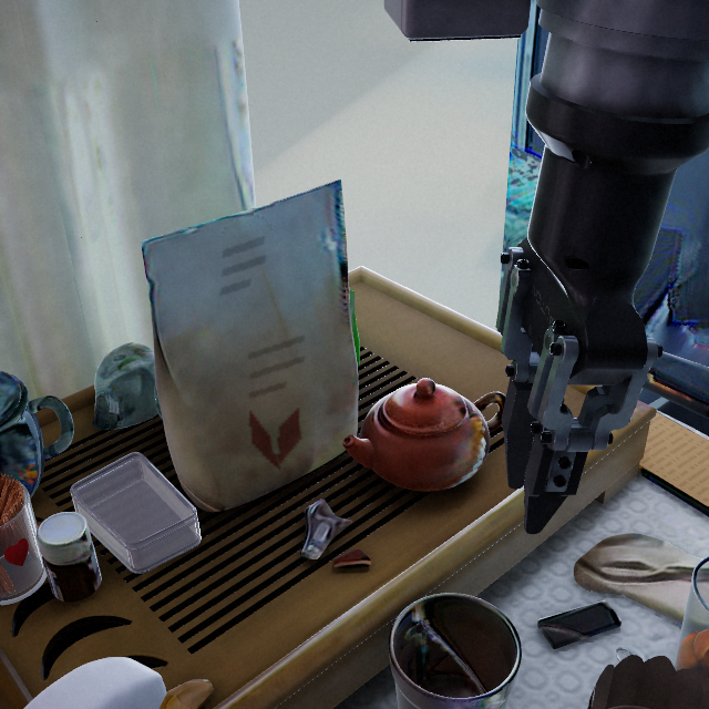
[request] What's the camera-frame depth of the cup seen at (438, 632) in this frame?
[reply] About 514 mm from the camera.
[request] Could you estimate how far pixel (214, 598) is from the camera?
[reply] Approximately 518 mm.
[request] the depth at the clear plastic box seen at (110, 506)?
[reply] It's 547 mm away.
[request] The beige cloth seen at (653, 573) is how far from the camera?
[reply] I'd estimate 595 mm.
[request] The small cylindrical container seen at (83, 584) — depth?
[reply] Close to 512 mm.
